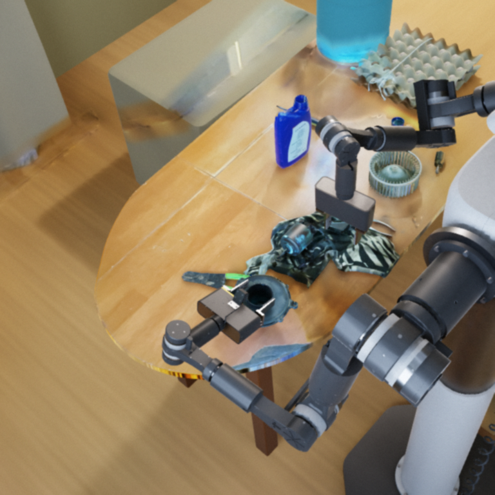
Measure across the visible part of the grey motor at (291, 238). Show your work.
Physical size ≈ 6.4 cm
Opposite edges: (286, 233), (302, 249)
Size in the image = √((302 − 286)² + (249 − 233)²) = 23 px
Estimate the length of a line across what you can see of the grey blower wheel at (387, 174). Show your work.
Physical size ≈ 14.7 cm
Opposite edges: (368, 175), (420, 174)
Size in the image = √((420 − 368)² + (175 − 174)²) = 52 px
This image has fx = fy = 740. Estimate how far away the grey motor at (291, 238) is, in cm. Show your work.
Depth = focal length × physical size ÷ size in the image = 740 × 6.4 ÷ 23 = 205.9 cm
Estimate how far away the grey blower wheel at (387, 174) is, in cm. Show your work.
Depth = focal length × physical size ÷ size in the image = 740 × 14.7 ÷ 52 = 209.2 cm
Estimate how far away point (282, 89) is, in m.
2.48
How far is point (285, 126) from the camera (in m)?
2.12
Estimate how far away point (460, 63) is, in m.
2.40
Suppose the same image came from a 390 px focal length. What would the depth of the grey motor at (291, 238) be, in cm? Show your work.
Depth = focal length × physical size ÷ size in the image = 390 × 6.4 ÷ 23 = 108.5 cm
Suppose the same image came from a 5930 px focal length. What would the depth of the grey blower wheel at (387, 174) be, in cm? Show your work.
Depth = focal length × physical size ÷ size in the image = 5930 × 14.7 ÷ 52 = 1676.4 cm
